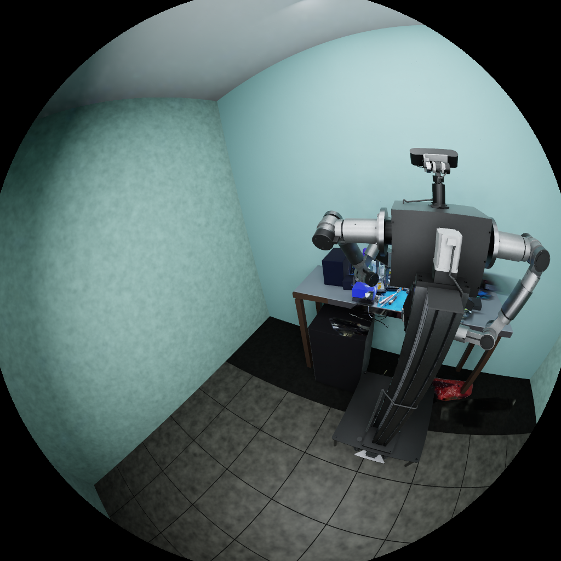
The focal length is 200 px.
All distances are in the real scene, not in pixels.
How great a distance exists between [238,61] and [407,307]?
1.723 m

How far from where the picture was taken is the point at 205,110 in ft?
4.171

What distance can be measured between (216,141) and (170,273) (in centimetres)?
123.7

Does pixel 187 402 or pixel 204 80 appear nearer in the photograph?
pixel 204 80

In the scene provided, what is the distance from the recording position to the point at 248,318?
6.994 ft

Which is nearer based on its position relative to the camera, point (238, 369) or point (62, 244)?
point (62, 244)

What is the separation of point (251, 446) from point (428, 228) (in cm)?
156.5

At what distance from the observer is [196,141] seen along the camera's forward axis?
130.2 cm

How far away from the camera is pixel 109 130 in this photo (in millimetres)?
714

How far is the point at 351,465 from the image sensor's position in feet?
2.708

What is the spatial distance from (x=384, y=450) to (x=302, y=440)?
0.610 meters

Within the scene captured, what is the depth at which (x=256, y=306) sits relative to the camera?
7.255ft

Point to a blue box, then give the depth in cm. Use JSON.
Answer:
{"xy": [369, 294], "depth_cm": 102.6}

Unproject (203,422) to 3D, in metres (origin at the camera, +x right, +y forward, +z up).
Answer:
(-0.624, 1.277, -1.147)

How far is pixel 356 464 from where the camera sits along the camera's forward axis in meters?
0.823

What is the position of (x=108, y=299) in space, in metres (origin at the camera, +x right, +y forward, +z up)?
(-1.096, 0.956, -0.120)

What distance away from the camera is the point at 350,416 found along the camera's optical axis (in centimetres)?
89.3

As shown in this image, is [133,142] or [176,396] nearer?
[133,142]
